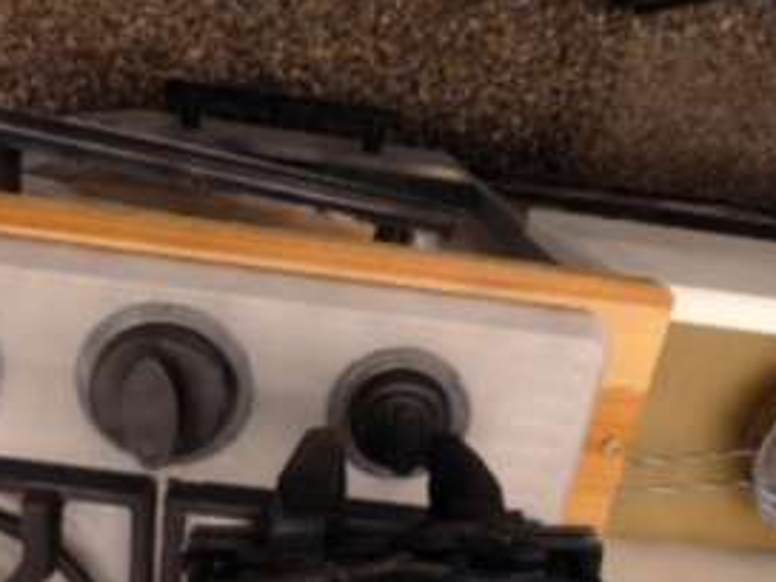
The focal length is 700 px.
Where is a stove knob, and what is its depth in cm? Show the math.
Position in the image: (383, 406)
Endpoints: (365, 456), (430, 376)
Size in the image = √((430 - 365)² + (456 - 376)²) = 103 px
Actual size ≈ 3.3 cm
Depth = focal length · actual size / size in the image = 700 · 3.3 / 103 = 22.4 cm
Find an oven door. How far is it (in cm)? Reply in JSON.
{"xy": [340, 152], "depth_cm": 56.2}
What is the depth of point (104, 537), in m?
0.257
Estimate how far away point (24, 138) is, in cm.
26.1
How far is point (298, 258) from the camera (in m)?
0.231
